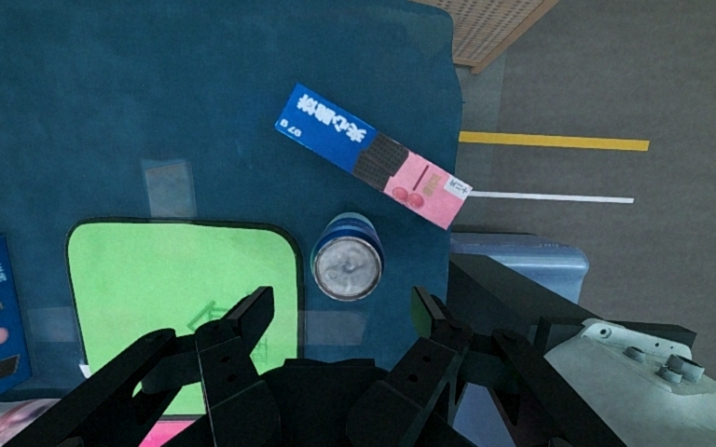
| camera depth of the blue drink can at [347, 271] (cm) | 17.4 |
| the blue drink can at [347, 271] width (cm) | 5.9 |
